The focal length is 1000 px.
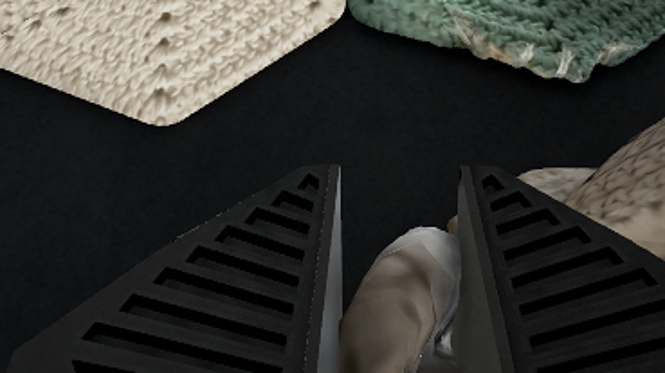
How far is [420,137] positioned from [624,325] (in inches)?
11.88

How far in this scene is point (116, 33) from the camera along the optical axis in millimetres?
409

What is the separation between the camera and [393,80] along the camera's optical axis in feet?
1.31

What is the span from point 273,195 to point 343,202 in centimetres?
26.9

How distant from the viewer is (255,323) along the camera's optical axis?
0.09 m

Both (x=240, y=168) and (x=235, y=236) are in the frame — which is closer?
(x=235, y=236)

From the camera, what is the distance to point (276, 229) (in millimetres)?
106

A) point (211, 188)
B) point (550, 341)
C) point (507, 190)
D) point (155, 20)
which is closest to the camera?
point (550, 341)

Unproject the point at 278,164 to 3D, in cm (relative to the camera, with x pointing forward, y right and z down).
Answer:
(38.7, -2.1, -0.8)

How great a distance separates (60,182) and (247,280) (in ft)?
1.01

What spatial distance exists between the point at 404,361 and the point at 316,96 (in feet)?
0.96

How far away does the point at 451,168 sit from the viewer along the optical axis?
38.3cm

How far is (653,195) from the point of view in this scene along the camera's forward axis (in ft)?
0.74

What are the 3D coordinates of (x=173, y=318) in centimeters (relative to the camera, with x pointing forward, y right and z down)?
(9.2, -1.4, 1.2)

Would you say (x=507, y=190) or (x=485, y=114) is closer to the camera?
(x=507, y=190)

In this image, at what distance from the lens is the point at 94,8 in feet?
1.36

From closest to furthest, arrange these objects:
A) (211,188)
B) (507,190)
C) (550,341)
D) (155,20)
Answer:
1. (550,341)
2. (507,190)
3. (211,188)
4. (155,20)

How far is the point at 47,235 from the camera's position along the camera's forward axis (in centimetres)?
37.9

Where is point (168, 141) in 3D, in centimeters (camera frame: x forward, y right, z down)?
(39.3, -6.4, -1.8)

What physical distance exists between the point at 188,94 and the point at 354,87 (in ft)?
0.21

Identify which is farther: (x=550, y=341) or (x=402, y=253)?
(x=402, y=253)

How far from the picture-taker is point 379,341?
11.3 centimetres

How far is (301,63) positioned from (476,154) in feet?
0.26
